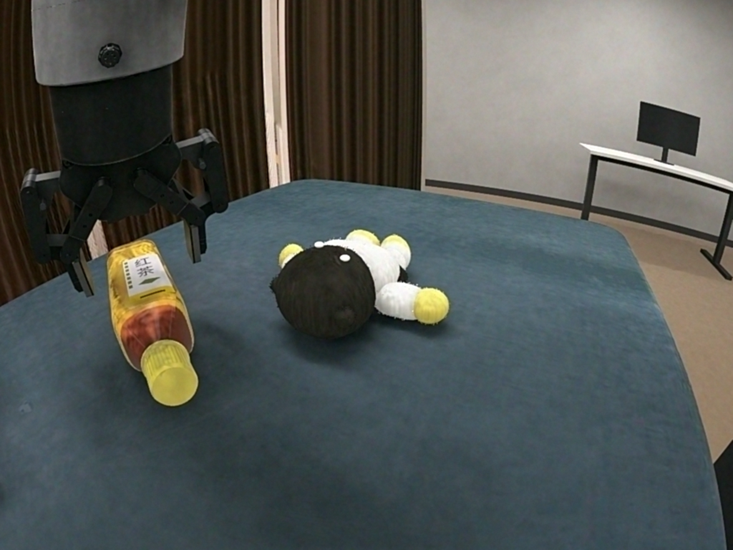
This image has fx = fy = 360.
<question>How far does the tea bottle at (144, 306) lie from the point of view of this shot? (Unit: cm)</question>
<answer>about 21.3 centimetres</answer>
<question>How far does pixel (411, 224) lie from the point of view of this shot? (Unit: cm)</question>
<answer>about 52.6 centimetres</answer>
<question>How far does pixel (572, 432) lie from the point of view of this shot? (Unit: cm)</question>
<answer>about 18.4 centimetres</answer>
